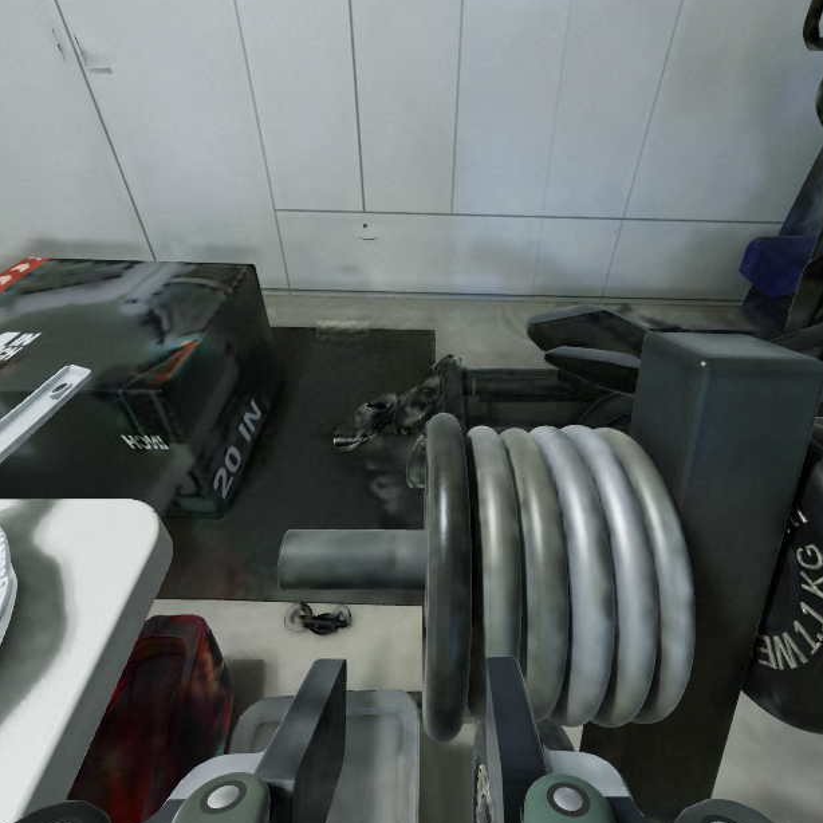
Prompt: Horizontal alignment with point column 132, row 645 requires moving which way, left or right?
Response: left

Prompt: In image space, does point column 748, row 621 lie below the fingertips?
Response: no

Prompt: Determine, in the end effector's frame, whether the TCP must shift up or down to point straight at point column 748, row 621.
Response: down

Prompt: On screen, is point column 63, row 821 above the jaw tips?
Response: no

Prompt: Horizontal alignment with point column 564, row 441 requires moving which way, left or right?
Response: right

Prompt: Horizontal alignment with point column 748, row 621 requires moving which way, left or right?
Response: right

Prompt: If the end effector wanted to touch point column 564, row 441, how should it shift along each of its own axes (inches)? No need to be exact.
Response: right 2 in, up 2 in and forward 3 in

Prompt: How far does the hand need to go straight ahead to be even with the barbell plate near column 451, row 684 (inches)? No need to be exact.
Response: 2 in

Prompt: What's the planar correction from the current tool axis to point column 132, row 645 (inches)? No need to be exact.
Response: left 9 in and down 4 in

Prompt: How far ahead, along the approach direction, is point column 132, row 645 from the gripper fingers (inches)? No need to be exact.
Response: 10 in

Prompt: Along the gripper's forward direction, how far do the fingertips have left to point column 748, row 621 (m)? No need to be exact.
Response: 0.10 m

